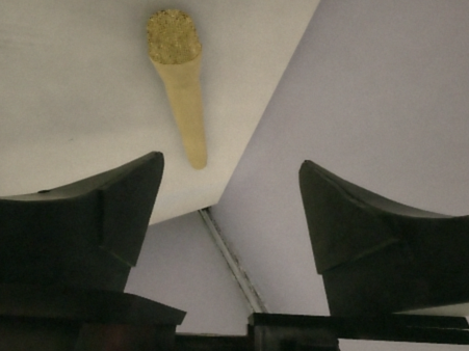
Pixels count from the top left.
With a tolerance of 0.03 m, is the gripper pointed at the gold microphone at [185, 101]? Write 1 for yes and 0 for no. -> 0
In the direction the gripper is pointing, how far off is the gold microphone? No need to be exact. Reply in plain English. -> 0.11 m in the pointing direction.
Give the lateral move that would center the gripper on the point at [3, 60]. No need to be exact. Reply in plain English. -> From here, 0.18 m to the left.
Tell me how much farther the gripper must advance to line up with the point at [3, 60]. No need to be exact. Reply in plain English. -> Estimated 0.07 m.
